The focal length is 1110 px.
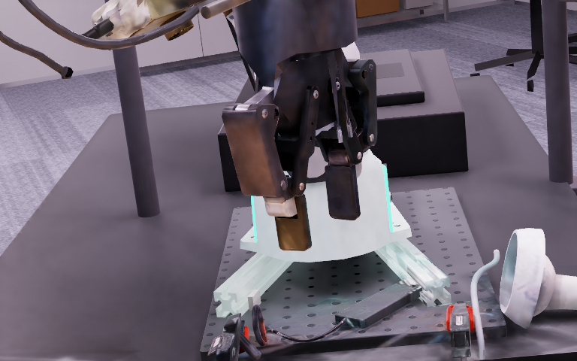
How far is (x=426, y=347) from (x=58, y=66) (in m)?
0.551

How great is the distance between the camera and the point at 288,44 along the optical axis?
2.162ft

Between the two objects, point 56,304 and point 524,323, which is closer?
point 524,323

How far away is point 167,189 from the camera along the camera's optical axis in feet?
5.513

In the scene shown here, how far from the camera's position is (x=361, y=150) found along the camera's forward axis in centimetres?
73.9

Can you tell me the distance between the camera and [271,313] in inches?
45.70

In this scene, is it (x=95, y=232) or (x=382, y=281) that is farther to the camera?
(x=95, y=232)

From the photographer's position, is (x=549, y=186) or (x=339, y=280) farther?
(x=549, y=186)

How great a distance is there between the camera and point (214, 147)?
188.8 centimetres

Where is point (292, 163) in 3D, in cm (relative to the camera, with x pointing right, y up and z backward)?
(0.3, 1.1, -69.4)

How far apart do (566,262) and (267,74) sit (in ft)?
2.199

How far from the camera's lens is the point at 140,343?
1155mm

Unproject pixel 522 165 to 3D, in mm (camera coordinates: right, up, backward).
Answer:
(336, 21, -1594)

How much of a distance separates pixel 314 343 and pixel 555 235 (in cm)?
38.7

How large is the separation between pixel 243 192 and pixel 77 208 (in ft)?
3.296

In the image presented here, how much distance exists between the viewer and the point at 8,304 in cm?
130.5

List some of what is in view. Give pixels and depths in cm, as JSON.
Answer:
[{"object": "hand controller", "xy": [526, 295], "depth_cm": 104.1}]

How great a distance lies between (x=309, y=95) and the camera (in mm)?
681
